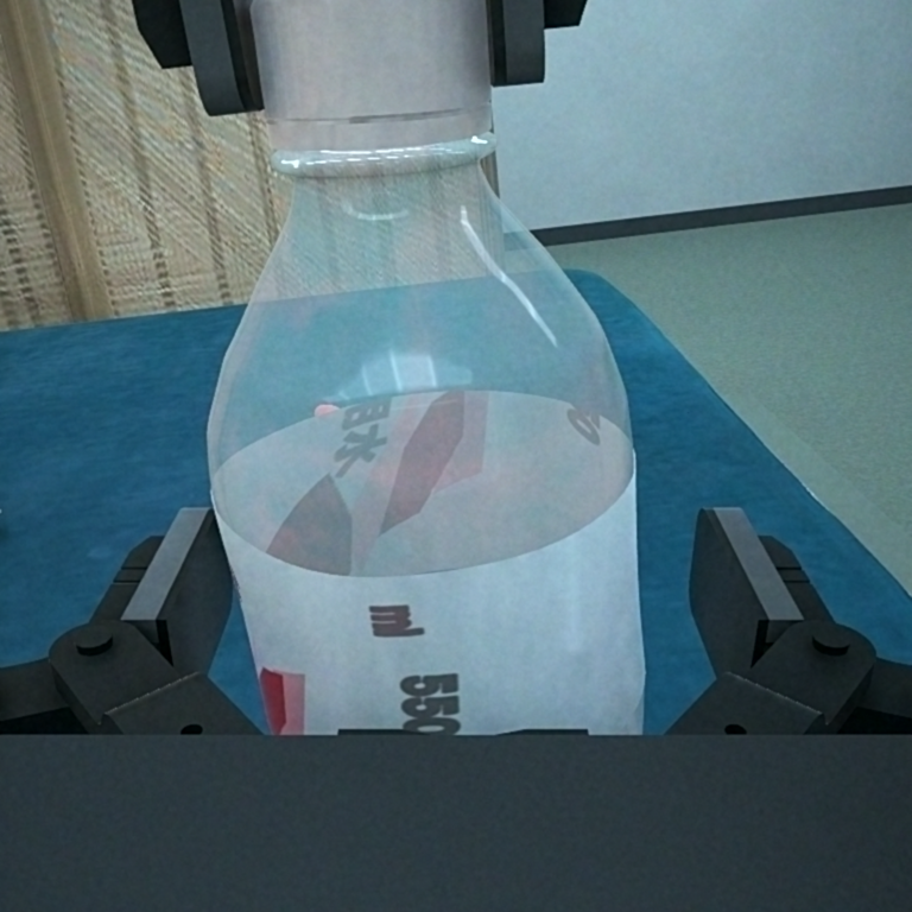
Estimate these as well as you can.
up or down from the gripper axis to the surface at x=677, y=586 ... down
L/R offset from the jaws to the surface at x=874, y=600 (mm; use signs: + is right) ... 162
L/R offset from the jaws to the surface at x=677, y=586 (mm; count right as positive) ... 91
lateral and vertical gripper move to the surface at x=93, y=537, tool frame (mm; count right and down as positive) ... [-187, 157]
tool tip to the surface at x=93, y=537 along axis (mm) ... 270
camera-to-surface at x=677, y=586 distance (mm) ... 399
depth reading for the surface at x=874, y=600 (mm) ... 376
